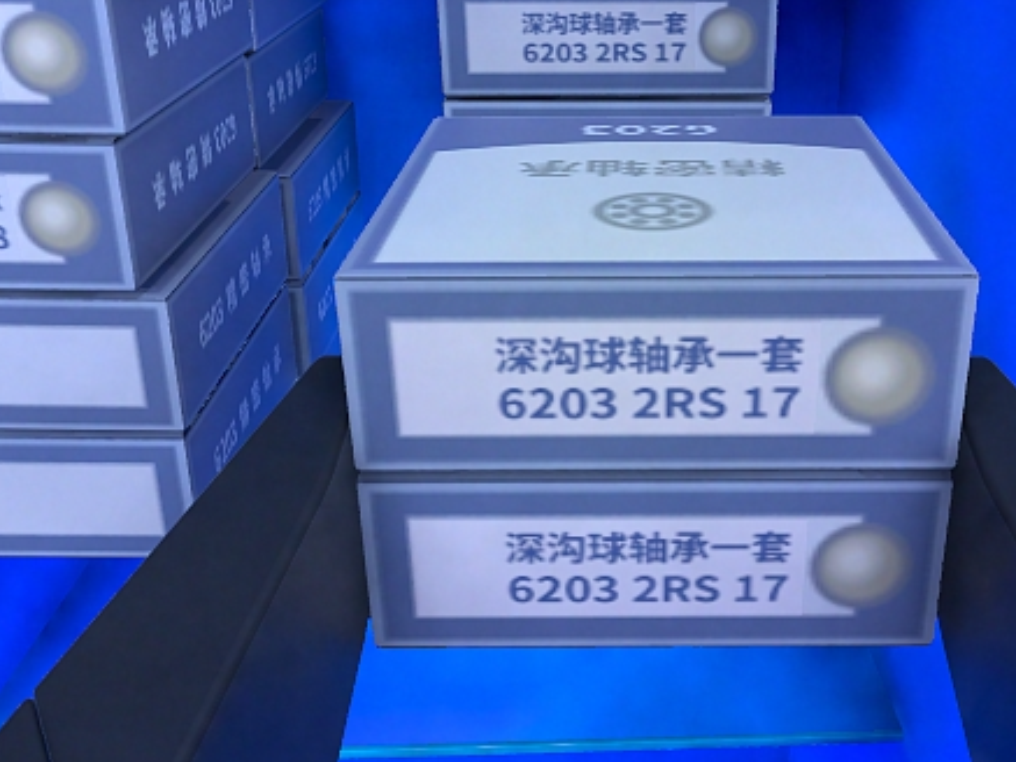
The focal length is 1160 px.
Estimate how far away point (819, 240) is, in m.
0.09
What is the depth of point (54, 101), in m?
0.11
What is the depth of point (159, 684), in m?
0.07
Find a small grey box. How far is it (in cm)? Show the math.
Location: (626, 296)
Opposite edges: (334, 293), (975, 293)
Span in the image = 975 − 334 = 641 px
Physical span ≈ 4.5 cm
Distance = focal length × physical span ÷ span in the image = 1160 × 4.5 ÷ 641 = 8.1 cm
